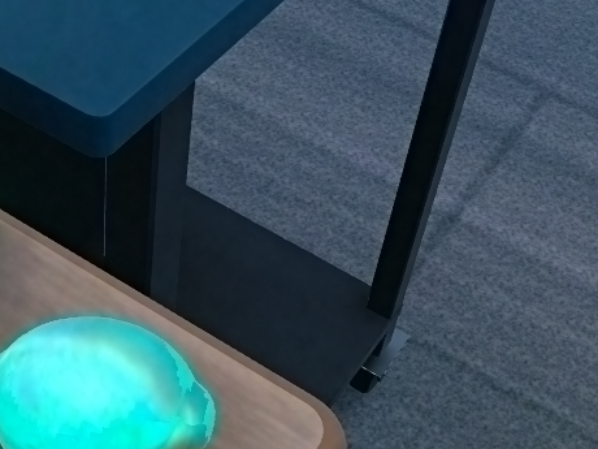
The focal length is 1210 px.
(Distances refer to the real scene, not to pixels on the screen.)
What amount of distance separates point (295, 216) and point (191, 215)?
0.807 feet

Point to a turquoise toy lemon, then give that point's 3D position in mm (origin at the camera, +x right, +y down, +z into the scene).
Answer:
[59,415], at (-59, 47, 296)

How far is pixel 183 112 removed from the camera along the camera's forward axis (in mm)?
513

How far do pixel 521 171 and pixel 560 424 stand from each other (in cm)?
38.7

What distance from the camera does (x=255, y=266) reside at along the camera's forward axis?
3.938ft

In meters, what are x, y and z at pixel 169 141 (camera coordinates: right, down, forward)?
(-0.055, -0.035, 0.514)

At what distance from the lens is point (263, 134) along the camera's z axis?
1547 millimetres

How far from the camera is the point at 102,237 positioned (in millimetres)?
1199

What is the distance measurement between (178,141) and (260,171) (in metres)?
0.98

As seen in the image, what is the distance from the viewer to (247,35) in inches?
66.08

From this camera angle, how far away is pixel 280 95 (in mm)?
1603

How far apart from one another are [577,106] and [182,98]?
4.087 feet

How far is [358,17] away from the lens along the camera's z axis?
173.9 centimetres

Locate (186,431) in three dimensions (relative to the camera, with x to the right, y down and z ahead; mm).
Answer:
(-29, 53, 308)

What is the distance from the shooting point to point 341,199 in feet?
4.88
